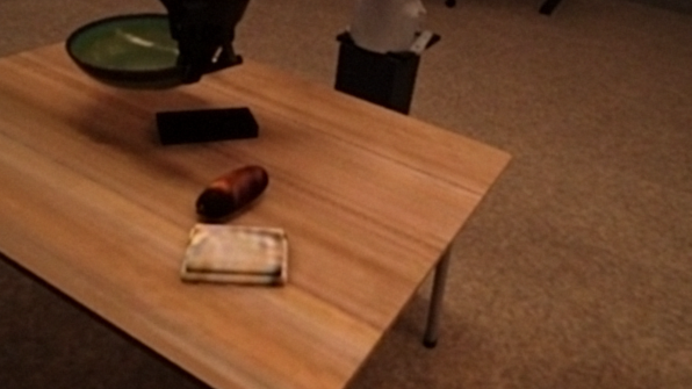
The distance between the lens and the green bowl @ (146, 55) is 83.0 centimetres.
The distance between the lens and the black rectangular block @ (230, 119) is 83.1 centimetres.
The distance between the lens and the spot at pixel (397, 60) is 118.8 centimetres.
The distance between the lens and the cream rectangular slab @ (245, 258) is 58.9 centimetres.
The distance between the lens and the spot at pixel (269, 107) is 92.9 centimetres.
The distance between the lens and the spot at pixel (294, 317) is 55.7 centimetres.
